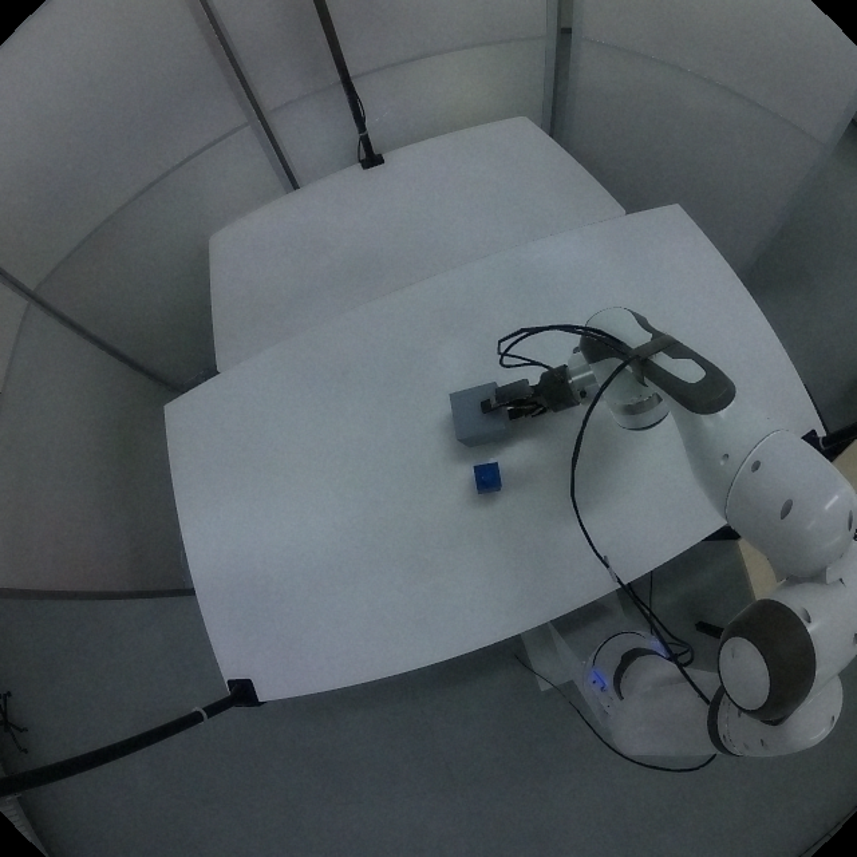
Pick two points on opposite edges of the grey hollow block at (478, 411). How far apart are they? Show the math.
True span ≈ 11.3 cm
Opposite edges: (473, 387), (486, 444)
Span in pixels = √((486 - 473)² + (444 - 387)²) = 58 px
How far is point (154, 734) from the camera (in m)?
0.41
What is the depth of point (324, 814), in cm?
116.3
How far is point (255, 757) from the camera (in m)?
1.28
